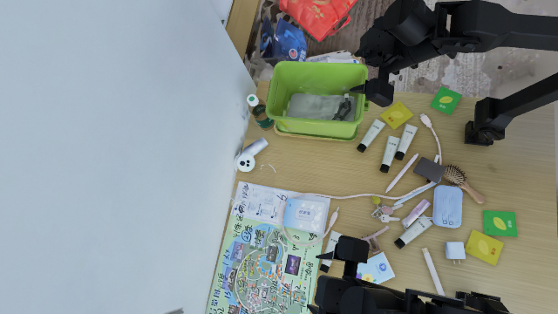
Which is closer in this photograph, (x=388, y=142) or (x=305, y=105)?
(x=388, y=142)

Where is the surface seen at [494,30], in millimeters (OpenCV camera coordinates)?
(334, -195, 483)

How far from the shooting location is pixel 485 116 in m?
0.74

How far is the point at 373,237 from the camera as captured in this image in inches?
33.06

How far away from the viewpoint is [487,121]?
0.74m

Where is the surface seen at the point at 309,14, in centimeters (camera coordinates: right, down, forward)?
(18.6, -88.1, 192.8)

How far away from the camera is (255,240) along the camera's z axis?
937mm

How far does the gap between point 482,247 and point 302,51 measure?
139.7 centimetres

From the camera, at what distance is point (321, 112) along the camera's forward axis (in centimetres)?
99.1

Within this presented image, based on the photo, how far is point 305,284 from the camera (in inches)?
34.36

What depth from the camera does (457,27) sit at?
0.50 metres

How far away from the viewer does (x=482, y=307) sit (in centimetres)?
63.1

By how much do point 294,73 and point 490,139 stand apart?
553 mm

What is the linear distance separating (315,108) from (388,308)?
0.69 metres

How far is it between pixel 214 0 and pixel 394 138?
29.78 inches

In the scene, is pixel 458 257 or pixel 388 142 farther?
pixel 388 142

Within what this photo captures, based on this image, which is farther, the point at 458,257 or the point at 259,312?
the point at 259,312

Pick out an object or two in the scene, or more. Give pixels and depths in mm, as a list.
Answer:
- charger plug (450, 248): 805 mm
- dark grey card case (434, 170): 871 mm
- green bin (312, 84): 970 mm
- yellow tea packet (390, 116): 959 mm
